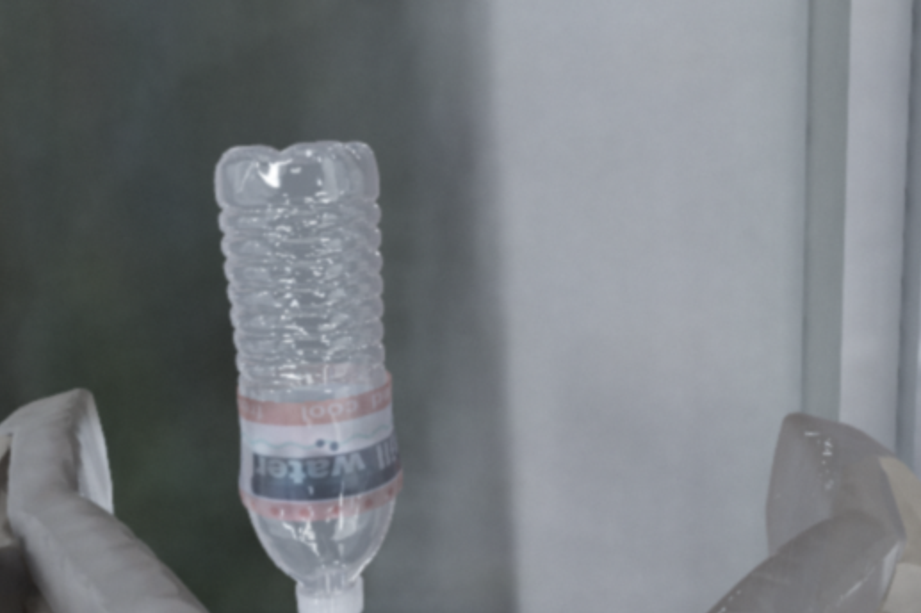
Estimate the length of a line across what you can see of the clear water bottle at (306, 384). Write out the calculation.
Actual size ≈ 6.6 cm
Opposite edges: (237, 390), (391, 378)
Size in the image = √((391 - 237)² + (390 - 378)²) = 154 px
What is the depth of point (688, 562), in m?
0.37
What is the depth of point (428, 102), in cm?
35.9
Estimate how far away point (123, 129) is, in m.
0.40
